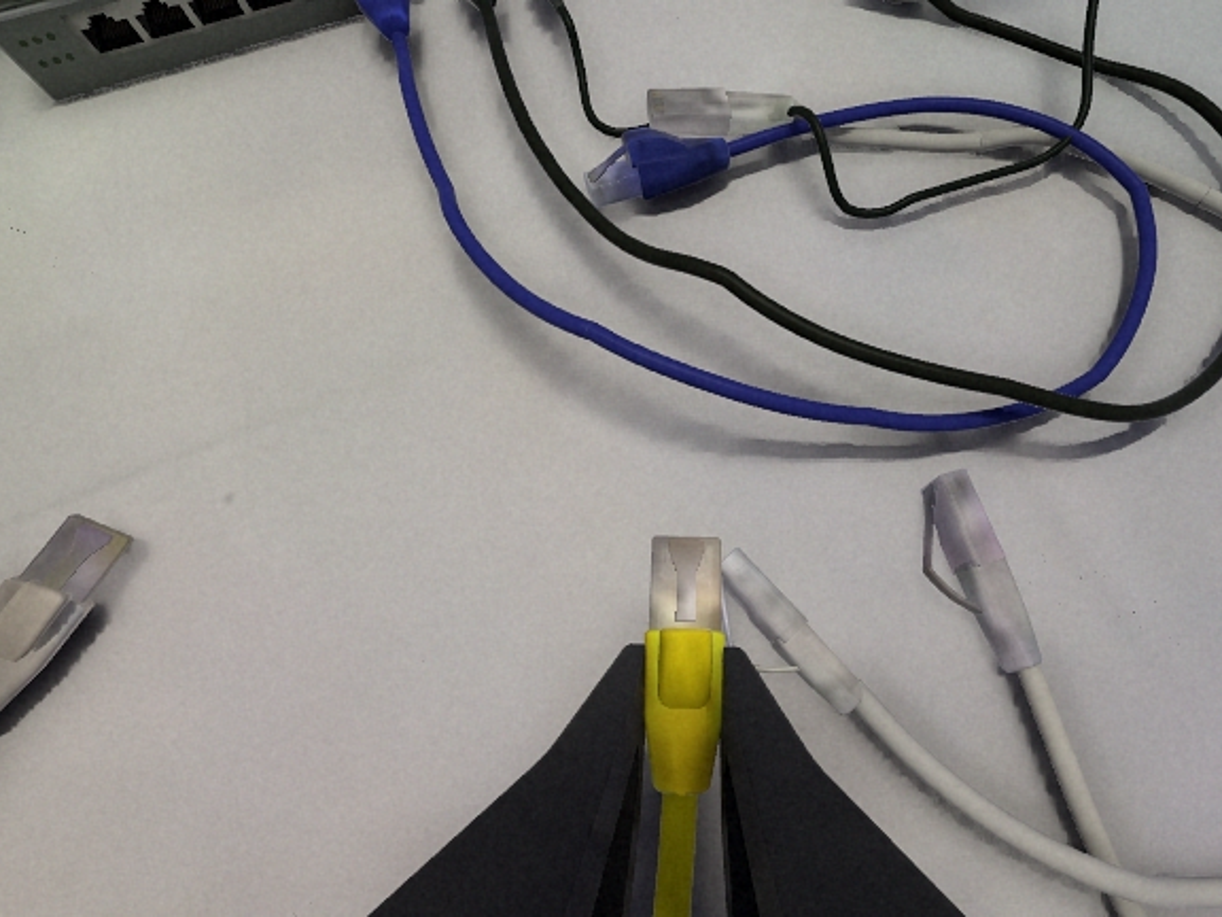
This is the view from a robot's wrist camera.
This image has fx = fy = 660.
Operator: Looking at the clear lead plug located at (972, 567), how wide is it in mm? Digits only.
Robot: 15
Operator: What would the clear lead plug located at (972, 567) measure tip to tip in mm? Digits only.
Robot: 43
Operator: Work out which of the yellow lead plug located at (677, 703) and the light gray cable plug located at (1, 661) is closer to the camera.
Robot: yellow lead plug
Operator: Okay, the blue network cable located at (438, 172) versus the clear lead plug located at (972, 567): which one's closer to the camera?
Robot: clear lead plug
